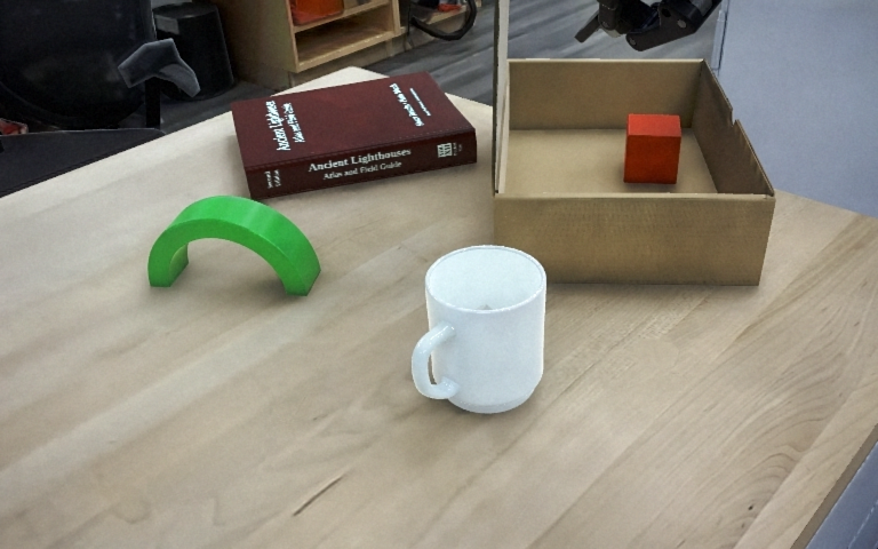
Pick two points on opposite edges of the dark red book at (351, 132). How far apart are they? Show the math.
Physical size ≈ 24.1 cm
Endpoints: (240, 152), (461, 114)
Apparent size = sqrt((461 - 240)^2 + (152 - 114)^2) = 224 px
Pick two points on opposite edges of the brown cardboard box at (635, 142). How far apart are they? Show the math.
Physical size ≈ 22.3 cm
Endpoints: (491, 141), (752, 144)
Apparent size = sqrt((752 - 491)^2 + (144 - 141)^2) = 261 px
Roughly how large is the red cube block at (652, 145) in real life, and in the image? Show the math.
Physical size ≈ 7.1 cm
Endpoints: (651, 183), (654, 114)
Apparent size = sqrt((654 - 651)^2 + (183 - 114)^2) = 69 px
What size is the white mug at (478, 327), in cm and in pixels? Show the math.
Physical size ≈ 11.3 cm
Endpoints: (475, 411), (482, 246)
Apparent size = sqrt((482 - 475)^2 + (411 - 246)^2) = 165 px
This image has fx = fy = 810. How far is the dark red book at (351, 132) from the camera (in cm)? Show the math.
Depth = focal length * physical size / apparent size = 810 * 24.1 / 224 = 87.1 cm
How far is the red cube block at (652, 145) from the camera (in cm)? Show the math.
Depth = focal length * physical size / apparent size = 810 * 7.1 / 69 = 83.3 cm
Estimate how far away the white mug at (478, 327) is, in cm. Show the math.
Depth = focal length * physical size / apparent size = 810 * 11.3 / 165 = 55.5 cm
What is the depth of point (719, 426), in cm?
52.5
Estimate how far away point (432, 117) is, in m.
0.885
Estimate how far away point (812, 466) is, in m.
0.493
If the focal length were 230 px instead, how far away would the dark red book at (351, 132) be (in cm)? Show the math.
Depth = focal length * physical size / apparent size = 230 * 24.1 / 224 = 24.7 cm
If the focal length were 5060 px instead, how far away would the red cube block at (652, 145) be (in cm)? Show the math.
Depth = focal length * physical size / apparent size = 5060 * 7.1 / 69 = 520.7 cm
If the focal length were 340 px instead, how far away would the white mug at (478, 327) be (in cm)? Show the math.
Depth = focal length * physical size / apparent size = 340 * 11.3 / 165 = 23.3 cm
